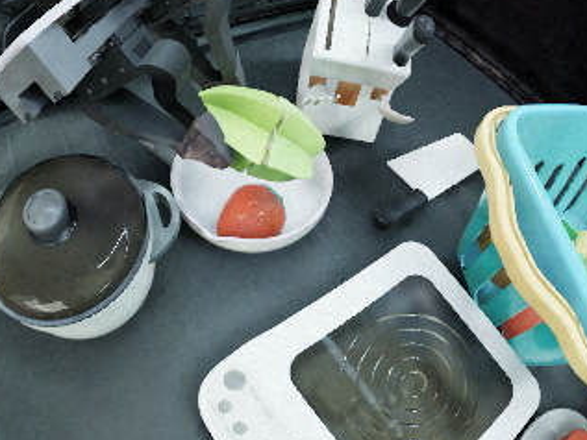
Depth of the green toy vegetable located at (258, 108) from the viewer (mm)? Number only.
194

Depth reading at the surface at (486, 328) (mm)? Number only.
233

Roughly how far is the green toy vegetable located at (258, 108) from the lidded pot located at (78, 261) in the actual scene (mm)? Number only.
126

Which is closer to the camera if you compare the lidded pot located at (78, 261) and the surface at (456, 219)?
lidded pot located at (78, 261)

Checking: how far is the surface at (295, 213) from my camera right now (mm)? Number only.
296

